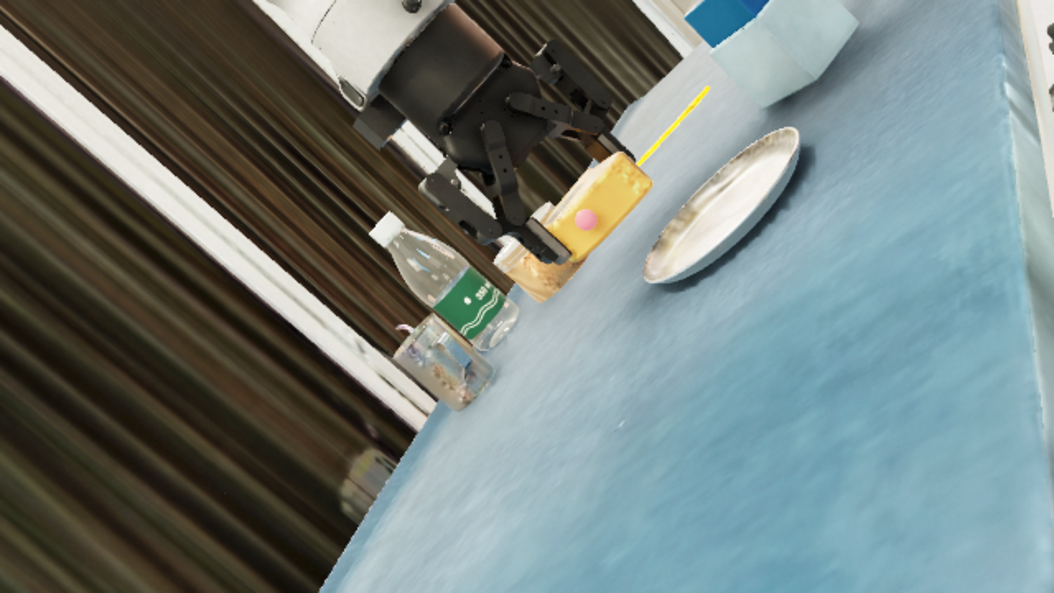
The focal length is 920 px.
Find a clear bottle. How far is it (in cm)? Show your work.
Position in the image: (443, 264)
Edges: (395, 237), (505, 334)
Apparent size = sqrt((505 - 395)^2 + (334 - 237)^2) = 147 px
Actual size: about 14.8 cm
Depth = focal length * actual size / apparent size = 920 * 14.8 / 147 = 92.6 cm
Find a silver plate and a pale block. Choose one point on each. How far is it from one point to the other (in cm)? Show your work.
Silver plate: pixel (702, 213), depth: about 66.6 cm
Pale block: pixel (789, 50), depth: about 68.9 cm
Gap in the image plane: about 14.2 cm
Depth gap = 68.9 - 66.6 = 2.3 cm
Straight-line distance = sqrt(gap in the image plane^2 + depth gap^2) = sqrt(14.2^2 + 2.3^2) = 14.4 cm
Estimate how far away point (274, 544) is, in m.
0.849
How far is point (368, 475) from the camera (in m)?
0.943
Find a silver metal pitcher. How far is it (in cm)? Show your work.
Position in the image: (435, 341)
Edges: (420, 381), (459, 336)
Apparent size = sqrt((459 - 420)^2 + (381 - 336)^2) = 60 px
Actual size: about 5.4 cm
Depth = focal length * actual size / apparent size = 920 * 5.4 / 60 = 82.8 cm
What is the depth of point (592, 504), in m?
0.456
